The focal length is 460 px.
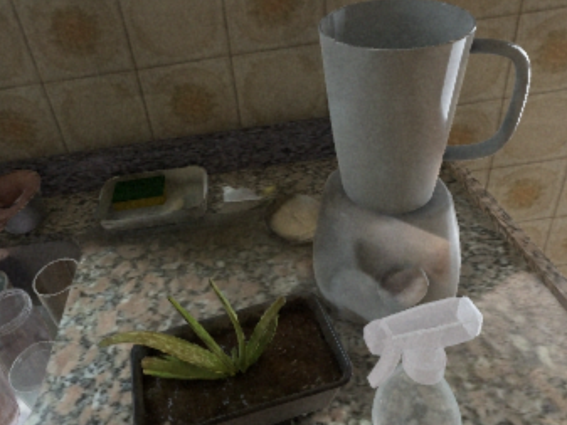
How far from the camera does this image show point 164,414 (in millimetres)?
457

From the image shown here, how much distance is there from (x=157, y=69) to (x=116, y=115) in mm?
109

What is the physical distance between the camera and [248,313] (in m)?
0.515

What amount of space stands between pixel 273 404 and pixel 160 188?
39.6 cm

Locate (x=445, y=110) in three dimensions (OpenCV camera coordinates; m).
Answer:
(0.136, -0.094, 0.409)

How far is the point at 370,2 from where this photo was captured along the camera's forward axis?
44.6 centimetres

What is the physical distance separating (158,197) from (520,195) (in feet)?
2.310

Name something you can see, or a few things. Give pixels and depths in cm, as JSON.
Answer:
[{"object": "dark planter tray", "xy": [217, 397], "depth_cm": 47.0}, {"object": "blender jug", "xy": [379, 96], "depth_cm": 38.7}]

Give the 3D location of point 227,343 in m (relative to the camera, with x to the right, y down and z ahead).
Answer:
(-0.063, 0.126, 0.509)

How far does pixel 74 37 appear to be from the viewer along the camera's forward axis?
0.618 meters

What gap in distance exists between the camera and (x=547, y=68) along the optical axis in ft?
2.589

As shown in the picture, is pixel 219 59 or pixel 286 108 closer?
pixel 219 59

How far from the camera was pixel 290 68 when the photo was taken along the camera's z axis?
0.711 m

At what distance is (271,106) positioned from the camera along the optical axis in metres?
0.754

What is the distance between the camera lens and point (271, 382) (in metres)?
0.480

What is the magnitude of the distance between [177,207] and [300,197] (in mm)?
195
